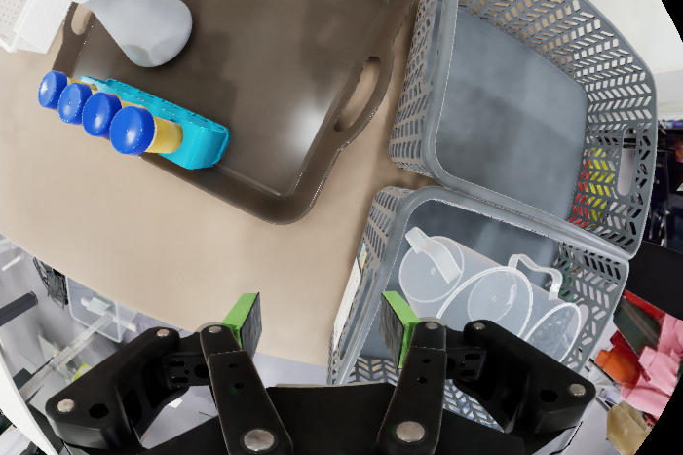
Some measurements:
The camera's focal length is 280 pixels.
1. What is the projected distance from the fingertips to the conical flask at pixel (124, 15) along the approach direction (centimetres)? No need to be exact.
Roughly 3 centimetres.
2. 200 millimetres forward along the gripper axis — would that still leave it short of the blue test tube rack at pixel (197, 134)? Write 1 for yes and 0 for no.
0
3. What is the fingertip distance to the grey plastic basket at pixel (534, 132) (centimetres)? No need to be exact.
roughly 32 centimetres
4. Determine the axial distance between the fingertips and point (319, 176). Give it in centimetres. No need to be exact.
About 12 centimetres, forward only.
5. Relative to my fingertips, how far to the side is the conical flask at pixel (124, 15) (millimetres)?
162 millimetres left, roughly.
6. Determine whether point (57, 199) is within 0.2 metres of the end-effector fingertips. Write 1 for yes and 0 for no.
0
